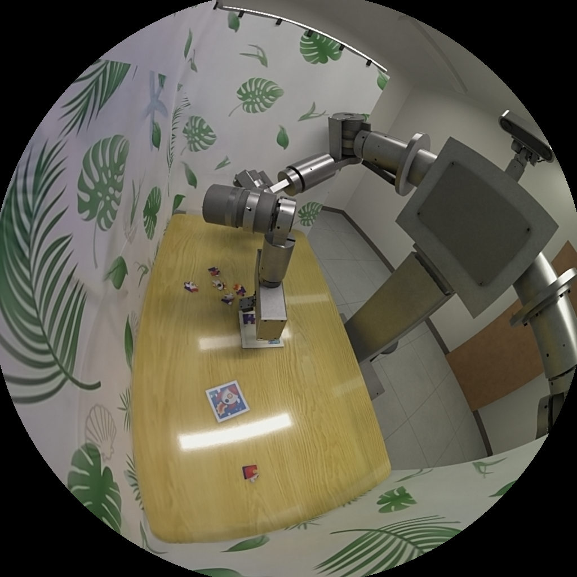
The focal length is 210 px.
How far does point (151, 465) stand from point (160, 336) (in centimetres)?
30.0

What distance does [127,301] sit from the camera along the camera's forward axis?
0.333 metres

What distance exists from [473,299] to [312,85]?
2.550ft

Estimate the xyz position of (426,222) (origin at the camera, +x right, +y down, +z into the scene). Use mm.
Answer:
(331, -158, 397)

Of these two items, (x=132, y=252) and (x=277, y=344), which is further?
(x=277, y=344)

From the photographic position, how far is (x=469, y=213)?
0.976 ft

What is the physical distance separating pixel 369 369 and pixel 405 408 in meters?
0.875

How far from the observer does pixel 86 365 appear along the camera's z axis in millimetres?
163

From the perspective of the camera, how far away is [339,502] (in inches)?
11.02

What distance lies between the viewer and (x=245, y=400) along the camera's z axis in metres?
0.401

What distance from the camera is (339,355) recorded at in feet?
1.862

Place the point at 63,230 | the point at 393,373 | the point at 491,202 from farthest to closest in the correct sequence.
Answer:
1. the point at 393,373
2. the point at 491,202
3. the point at 63,230

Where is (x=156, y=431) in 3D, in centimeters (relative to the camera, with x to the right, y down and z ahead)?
(-26.5, 28.6, 28.1)

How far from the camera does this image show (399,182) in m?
0.440

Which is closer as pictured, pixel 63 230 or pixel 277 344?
pixel 63 230

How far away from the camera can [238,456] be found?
31.2 centimetres

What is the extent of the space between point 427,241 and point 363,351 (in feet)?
1.302
